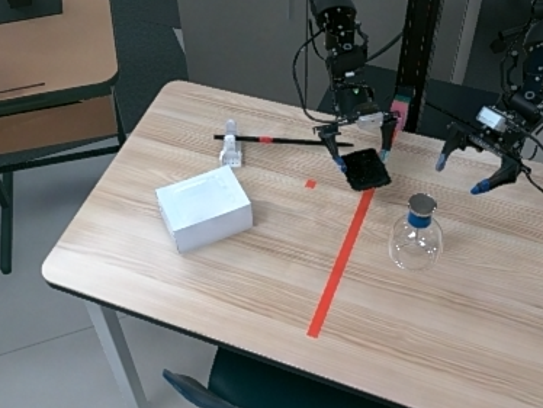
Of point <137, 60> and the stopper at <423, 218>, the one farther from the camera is point <137, 60>.
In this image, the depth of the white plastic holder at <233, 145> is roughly 5.1 feet.
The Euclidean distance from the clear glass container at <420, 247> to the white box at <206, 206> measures 1.3 feet.
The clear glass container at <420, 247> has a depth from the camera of 4.3 feet.
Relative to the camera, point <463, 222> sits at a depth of 4.7 feet.
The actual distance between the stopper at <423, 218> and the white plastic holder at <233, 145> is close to 1.5 feet.
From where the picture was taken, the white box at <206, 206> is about 4.5 feet away.
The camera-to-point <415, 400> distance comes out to 4.0 feet.
